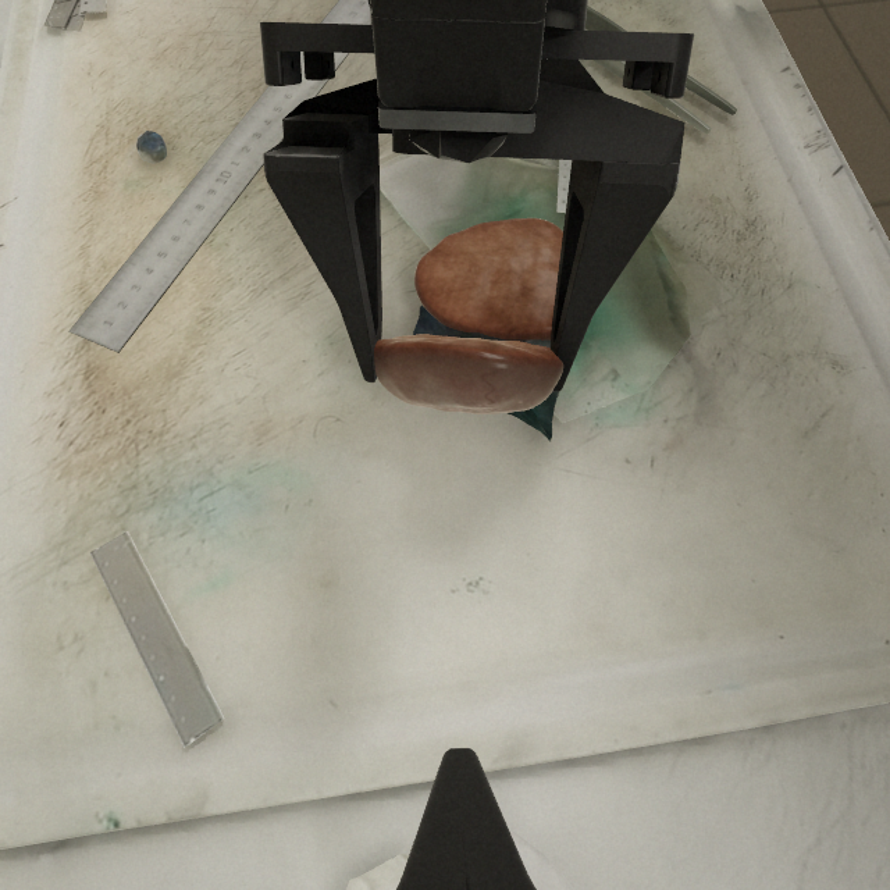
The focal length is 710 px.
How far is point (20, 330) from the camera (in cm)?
30.1
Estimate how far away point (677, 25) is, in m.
0.380
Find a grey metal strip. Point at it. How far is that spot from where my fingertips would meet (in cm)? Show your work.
Where the fingertips would meet: pixel (459, 774), depth: about 11.9 cm
Grey metal strip: pixel (150, 625), depth: about 24.5 cm
Ahead = object depth - fingertip depth = 24.5 - 11.9 = 12.6 cm
Right of the fingertips: about -10.3 cm
Down from the fingertips: about 0.7 cm
Total distance = sqrt(ahead^2 + right^2 + down^2) = sqrt(12.6^2 + (-10.3)^2 + 0.7^2) = 16.3 cm
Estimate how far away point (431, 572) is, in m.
0.254
